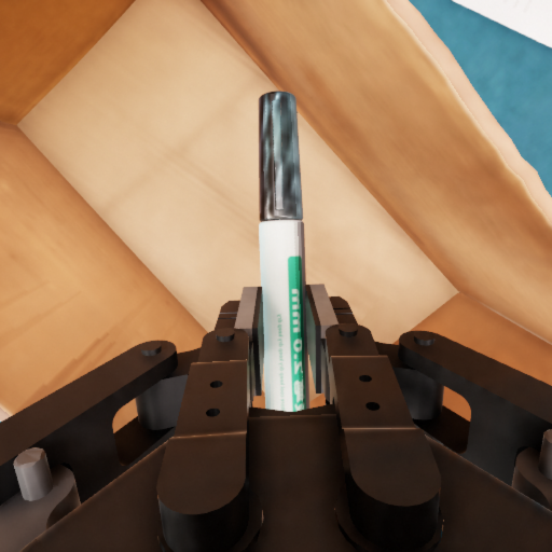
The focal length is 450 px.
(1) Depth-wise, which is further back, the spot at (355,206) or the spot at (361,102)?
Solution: The spot at (355,206)
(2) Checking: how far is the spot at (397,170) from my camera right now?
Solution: About 0.173 m
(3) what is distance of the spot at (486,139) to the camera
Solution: About 0.102 m
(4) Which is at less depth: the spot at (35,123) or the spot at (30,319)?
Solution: The spot at (30,319)
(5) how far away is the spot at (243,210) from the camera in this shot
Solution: About 0.244 m
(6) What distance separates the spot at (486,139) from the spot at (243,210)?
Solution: About 0.156 m
